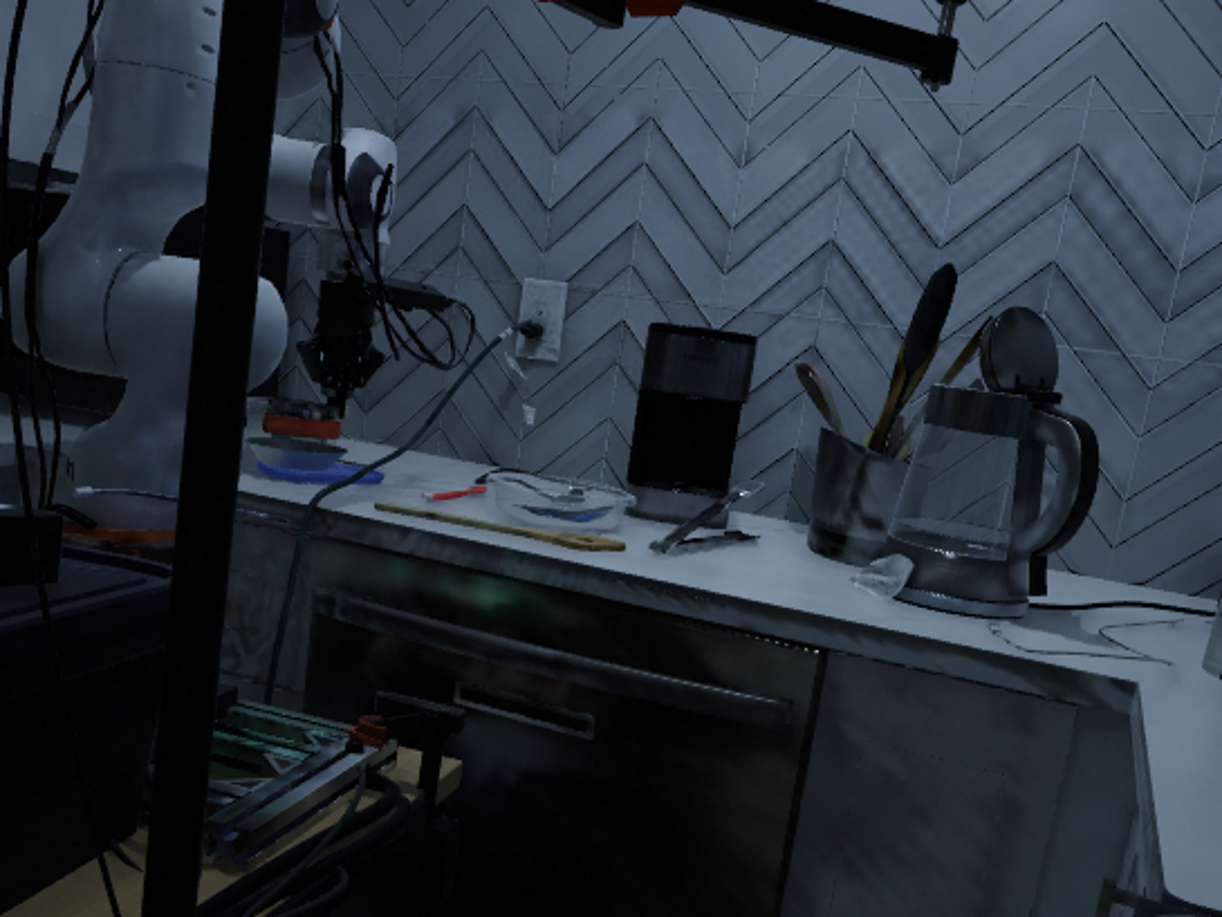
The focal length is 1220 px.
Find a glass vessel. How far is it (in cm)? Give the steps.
Position in the image: (980, 436)
Opposite edges: (967, 598), (1045, 323)
Span in pixels = sqrt((1045 - 967)**2 + (598 - 323)**2) = 286 px
Actual span ~ 29.6 cm
Depth = focal length * actual span / span in pixels = 1220 * 29.6 / 286 = 126.3 cm
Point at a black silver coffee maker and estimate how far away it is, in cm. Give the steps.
Position in the image: (671, 424)
Opposite edges: (675, 524), (703, 327)
Span in pixels = sqrt((703 - 675)**2 + (524 - 327)**2) = 199 px
Actual span ~ 25.5 cm
Depth = focal length * actual span / span in pixels = 1220 * 25.5 / 199 = 156.3 cm
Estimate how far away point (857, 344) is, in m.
1.740
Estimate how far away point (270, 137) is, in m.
0.653
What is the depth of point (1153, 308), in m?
1.578
